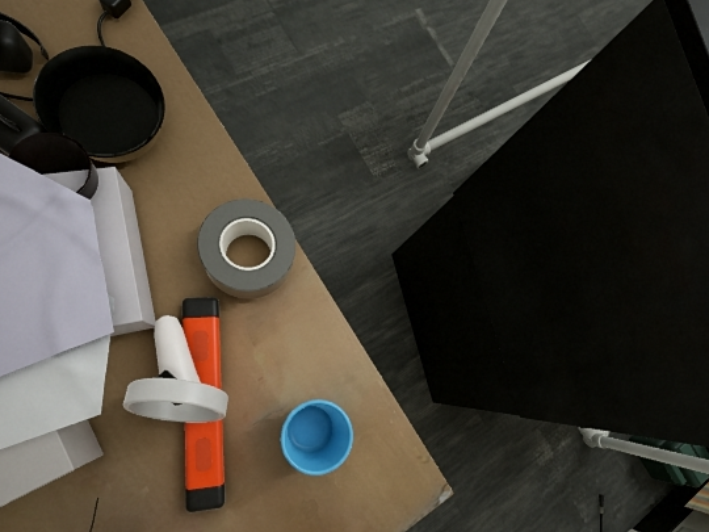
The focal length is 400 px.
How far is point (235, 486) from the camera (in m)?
0.474
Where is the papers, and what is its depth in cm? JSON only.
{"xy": [80, 392], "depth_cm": 38.6}
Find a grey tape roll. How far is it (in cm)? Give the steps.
Pixel: (219, 230)
Endpoints: (246, 198), (246, 298)
Size in pixels = 298 − 198 = 100 px
Physical size ≈ 11.8 cm
Depth = focal length × physical size ÷ size in pixels = 400 × 11.8 ÷ 100 = 47.2 cm
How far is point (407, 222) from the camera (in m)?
1.357
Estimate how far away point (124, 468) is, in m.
0.453
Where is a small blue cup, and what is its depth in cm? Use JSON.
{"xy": [311, 430], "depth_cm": 49.8}
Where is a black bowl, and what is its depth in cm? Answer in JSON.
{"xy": [124, 99], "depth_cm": 51.1}
